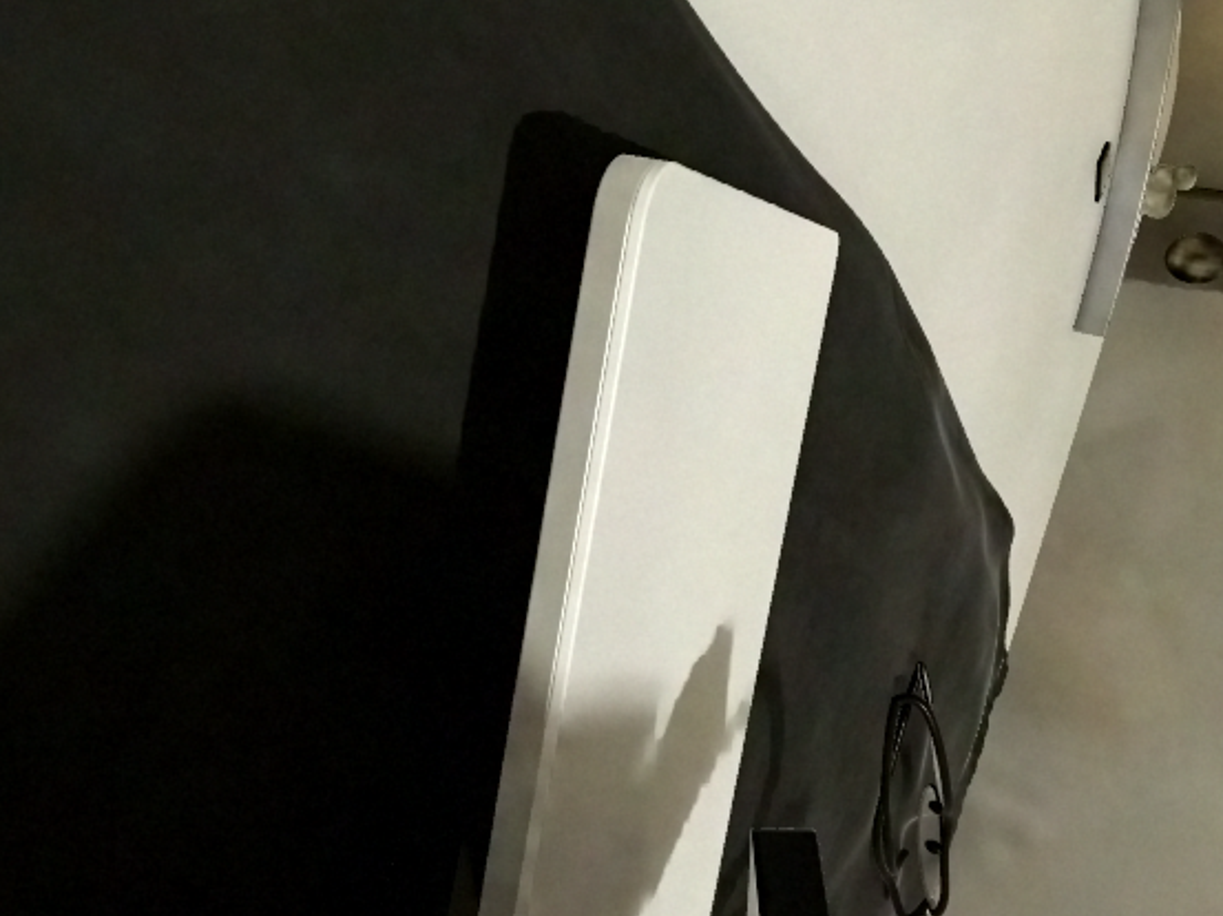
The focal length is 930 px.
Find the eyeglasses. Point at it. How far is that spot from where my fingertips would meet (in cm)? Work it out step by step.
Where the fingertips would meet: at (613, 887), depth: about 11.2 cm
Eyeglasses: at (881, 835), depth: about 35.8 cm
Forward = object depth - fingertip depth = 35.8 - 11.2 = 24.6 cm
Right of the fingertips: about 8.6 cm
Down from the fingertips: about 12.5 cm
Straight-line distance = sqrt(forward^2 + right^2 + down^2) = sqrt(24.6^2 + 8.6^2 + 12.5^2) = 28.9 cm
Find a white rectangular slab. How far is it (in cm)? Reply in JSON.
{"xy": [638, 410], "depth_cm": 8.8}
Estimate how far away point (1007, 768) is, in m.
0.837
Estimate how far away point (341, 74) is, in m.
0.093
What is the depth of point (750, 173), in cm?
16.9
